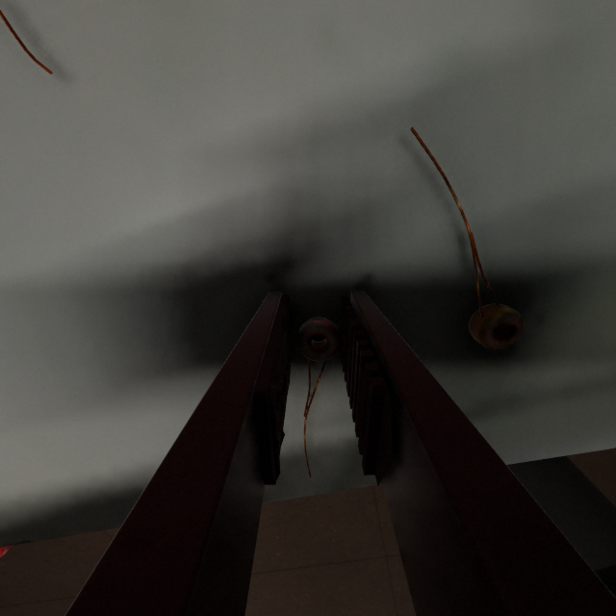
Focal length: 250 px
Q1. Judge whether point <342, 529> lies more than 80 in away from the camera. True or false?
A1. False

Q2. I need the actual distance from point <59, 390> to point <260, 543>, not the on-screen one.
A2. Straight line: 71.6 in.

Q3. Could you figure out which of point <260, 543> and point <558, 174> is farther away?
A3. Point <260, 543>, I'd say.

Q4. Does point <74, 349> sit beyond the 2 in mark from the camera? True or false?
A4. True

